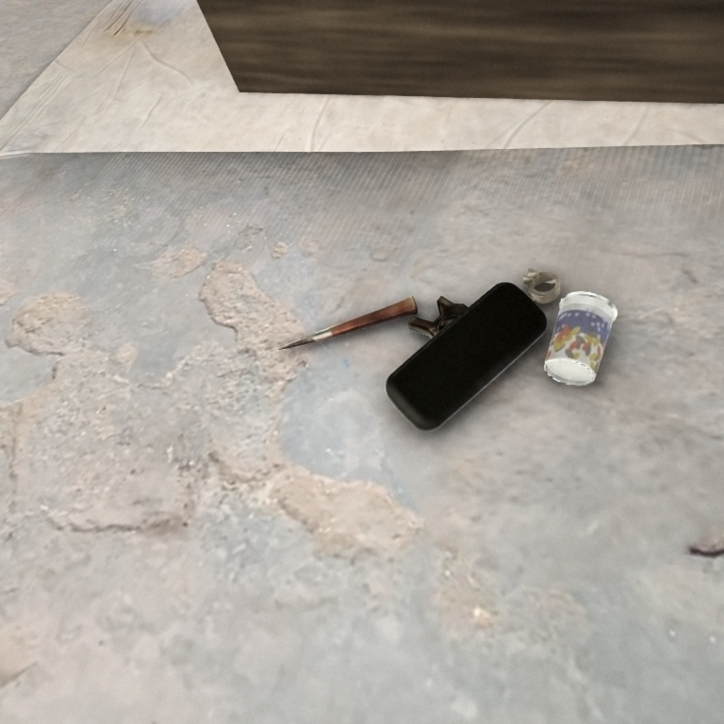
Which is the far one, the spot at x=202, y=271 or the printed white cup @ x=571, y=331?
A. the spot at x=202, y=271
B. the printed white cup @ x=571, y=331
A
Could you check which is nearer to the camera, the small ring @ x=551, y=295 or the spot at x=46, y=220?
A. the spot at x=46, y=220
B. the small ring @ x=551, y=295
B
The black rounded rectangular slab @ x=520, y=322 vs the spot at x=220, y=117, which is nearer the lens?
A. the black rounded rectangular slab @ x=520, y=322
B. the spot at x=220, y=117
A
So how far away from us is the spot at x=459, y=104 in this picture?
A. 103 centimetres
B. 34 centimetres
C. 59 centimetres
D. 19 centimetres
C
